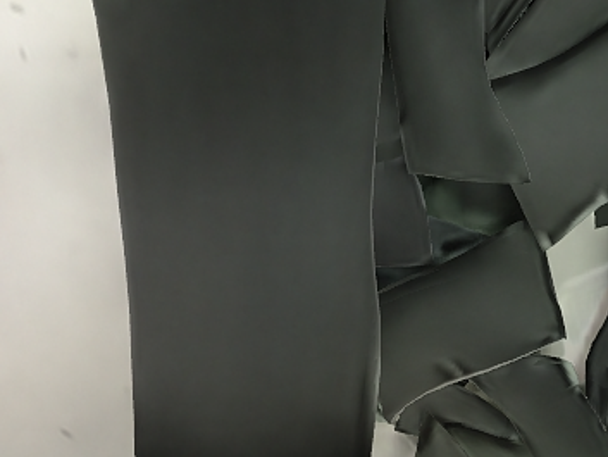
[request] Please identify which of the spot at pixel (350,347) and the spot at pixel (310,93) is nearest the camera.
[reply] spot at pixel (310,93)
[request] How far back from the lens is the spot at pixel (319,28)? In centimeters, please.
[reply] 6.4
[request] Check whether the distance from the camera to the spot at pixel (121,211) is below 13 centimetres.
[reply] yes
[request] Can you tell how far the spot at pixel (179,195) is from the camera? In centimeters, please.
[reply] 7.4
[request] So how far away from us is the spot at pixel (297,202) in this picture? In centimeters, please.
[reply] 7.3
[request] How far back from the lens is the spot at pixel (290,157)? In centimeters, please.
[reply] 7.0
